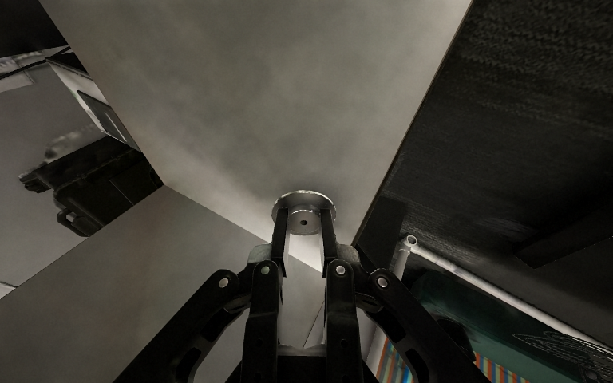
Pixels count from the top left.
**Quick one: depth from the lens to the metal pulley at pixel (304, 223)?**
13.9 centimetres from the camera.

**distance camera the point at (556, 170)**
47.2 centimetres from the camera.

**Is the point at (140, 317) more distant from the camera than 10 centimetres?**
Yes.

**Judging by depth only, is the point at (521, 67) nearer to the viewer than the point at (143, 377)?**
No.

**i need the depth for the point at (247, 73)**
Roughly 11.5 centimetres from the viewpoint.

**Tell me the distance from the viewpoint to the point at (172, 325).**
Looks like 8.1 centimetres.

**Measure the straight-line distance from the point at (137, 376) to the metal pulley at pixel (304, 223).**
About 9.8 centimetres apart.

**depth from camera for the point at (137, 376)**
Roughly 7.0 centimetres.

